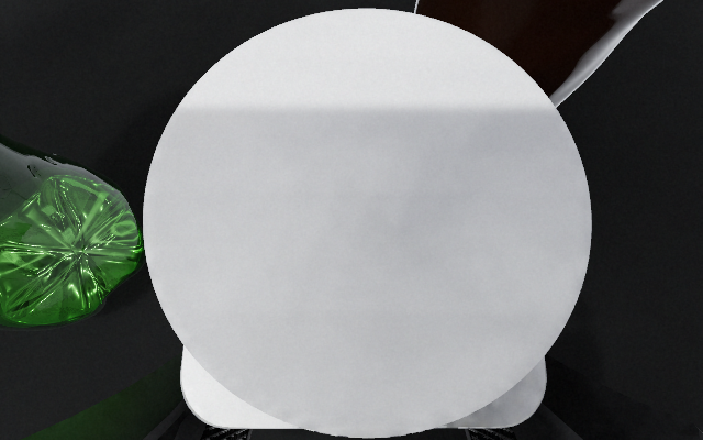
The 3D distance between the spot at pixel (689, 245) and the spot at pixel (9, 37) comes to 35 centimeters.
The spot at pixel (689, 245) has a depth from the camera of 16 centimeters.
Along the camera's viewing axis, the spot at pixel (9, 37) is 19 centimeters out.
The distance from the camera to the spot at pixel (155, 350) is 15 centimeters.
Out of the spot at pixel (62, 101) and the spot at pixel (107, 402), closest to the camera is the spot at pixel (107, 402).
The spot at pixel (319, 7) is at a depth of 20 centimeters.
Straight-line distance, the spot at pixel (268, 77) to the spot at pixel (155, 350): 15 centimeters.
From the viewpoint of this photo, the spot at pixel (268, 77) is 3 centimeters away.
